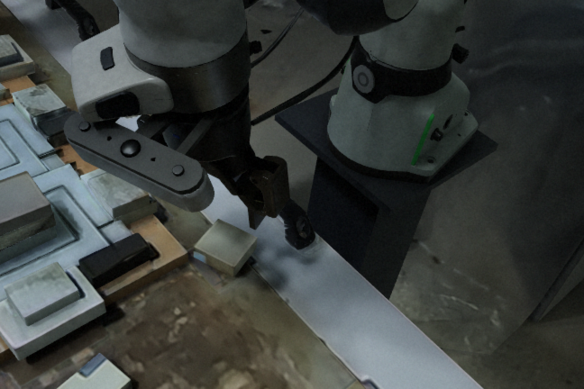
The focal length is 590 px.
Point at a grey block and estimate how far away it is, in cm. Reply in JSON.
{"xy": [10, 204], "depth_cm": 55.9}
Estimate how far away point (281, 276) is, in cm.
65.8
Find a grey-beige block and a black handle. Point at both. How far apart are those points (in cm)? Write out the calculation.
Grey-beige block: pixel (229, 242), depth ≈ 64.4 cm
Black handle: pixel (299, 221), depth ≈ 68.7 cm
Offset in the image plane ≈ 7.8 cm
Depth offset = 68.7 − 64.4 = 4.3 cm
Straight-line distance = √(offset in the image plane² + depth offset²) = √(7.8² + 4.3²) = 8.9 cm
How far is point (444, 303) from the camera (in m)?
1.770
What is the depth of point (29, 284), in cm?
53.6
